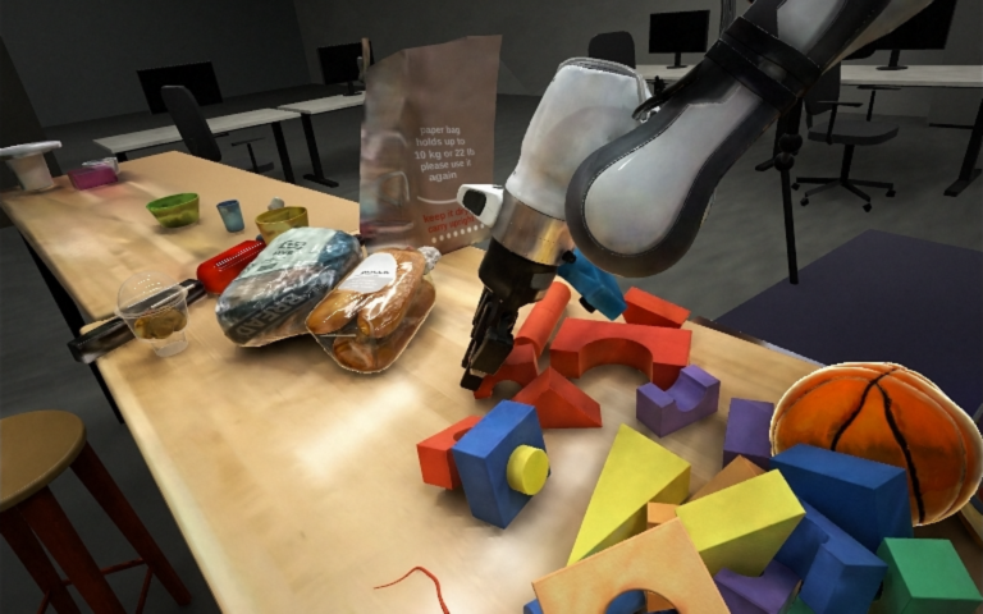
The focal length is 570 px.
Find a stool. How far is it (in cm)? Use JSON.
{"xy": [56, 436], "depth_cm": 118.6}
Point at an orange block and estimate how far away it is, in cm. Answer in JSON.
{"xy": [652, 554], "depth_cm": 24.9}
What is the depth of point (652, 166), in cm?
38.0
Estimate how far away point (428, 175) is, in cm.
95.7
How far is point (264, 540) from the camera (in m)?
0.492
